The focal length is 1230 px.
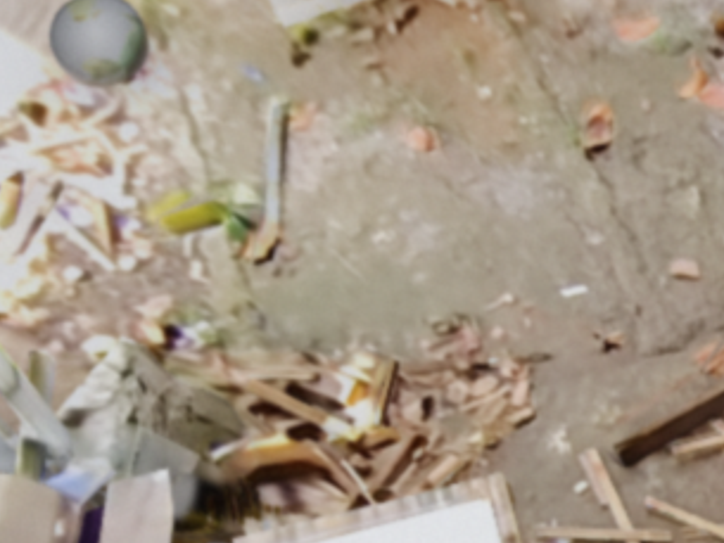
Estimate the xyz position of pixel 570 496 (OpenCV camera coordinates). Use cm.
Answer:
(44.1, 47.7, 259.3)

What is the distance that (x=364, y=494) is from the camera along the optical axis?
2695 millimetres

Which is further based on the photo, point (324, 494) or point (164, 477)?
point (324, 494)

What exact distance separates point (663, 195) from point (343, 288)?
830 millimetres

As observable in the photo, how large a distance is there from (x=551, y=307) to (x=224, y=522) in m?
0.898

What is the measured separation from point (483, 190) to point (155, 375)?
38.25 inches

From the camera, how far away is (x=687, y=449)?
2.557 meters

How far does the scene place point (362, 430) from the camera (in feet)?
9.152

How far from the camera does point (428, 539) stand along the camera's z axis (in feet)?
6.919

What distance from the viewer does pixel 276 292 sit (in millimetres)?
3166

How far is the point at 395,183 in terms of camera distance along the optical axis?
3.277 m

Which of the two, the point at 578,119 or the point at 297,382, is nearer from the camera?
the point at 297,382

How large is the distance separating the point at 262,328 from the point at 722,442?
117.0cm

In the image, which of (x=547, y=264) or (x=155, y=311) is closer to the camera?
(x=547, y=264)

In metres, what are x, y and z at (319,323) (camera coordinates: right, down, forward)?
(-0.105, 0.129, 3.067)

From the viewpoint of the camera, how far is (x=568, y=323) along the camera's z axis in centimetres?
285.6

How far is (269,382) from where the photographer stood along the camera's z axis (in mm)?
2945

